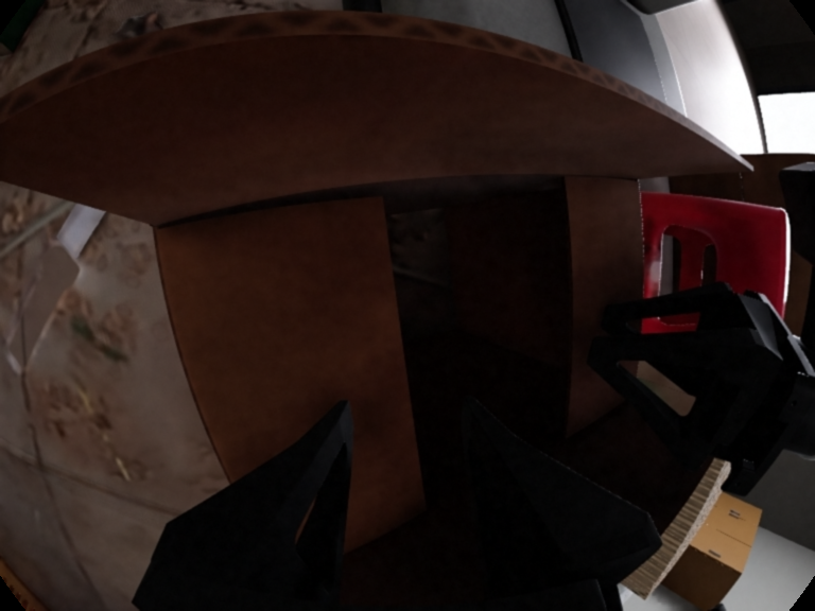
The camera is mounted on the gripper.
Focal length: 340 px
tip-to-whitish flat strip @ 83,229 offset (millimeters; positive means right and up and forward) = -336, 55, 158
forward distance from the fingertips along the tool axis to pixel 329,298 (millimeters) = 18
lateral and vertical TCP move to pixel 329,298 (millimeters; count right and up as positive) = -26, 35
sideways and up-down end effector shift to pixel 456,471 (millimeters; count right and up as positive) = 29, -83
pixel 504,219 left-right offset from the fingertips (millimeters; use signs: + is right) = 95
